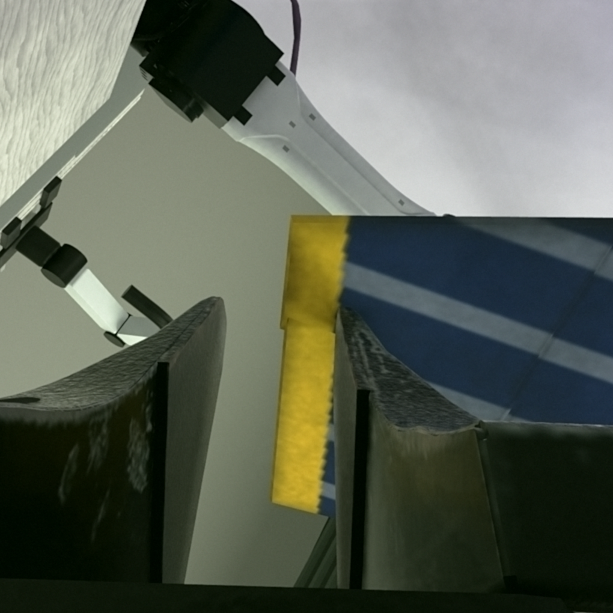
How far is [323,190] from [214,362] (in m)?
0.352

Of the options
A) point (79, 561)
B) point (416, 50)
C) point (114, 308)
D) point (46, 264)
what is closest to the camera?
point (79, 561)

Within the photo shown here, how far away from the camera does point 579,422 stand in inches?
6.15

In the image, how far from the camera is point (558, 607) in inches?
1.09

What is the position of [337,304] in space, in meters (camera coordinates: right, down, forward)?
(0.008, -0.001, 0.150)

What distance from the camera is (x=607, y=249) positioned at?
0.429 feet

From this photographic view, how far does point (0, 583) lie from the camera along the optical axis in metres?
0.027

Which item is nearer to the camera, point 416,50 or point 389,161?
point 416,50

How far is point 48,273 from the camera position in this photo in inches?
39.06

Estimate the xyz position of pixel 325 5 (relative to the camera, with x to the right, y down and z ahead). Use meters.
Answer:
(0.024, -0.377, 0.733)

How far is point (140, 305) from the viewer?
3.175 ft

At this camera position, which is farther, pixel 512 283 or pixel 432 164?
pixel 432 164

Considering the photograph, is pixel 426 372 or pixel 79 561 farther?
pixel 426 372

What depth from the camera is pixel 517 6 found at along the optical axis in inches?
24.48

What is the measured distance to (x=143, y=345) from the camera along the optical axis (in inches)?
4.03

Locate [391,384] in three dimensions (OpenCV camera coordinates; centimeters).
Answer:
(1.3, 1.2, 9.0)

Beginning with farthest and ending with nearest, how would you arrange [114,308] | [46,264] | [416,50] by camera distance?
[114,308]
[46,264]
[416,50]

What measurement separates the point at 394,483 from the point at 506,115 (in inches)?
29.72

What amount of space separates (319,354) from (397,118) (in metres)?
0.725

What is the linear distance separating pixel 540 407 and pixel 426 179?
77.1cm

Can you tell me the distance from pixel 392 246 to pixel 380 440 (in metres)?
0.073

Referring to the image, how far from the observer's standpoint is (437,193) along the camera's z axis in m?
0.898
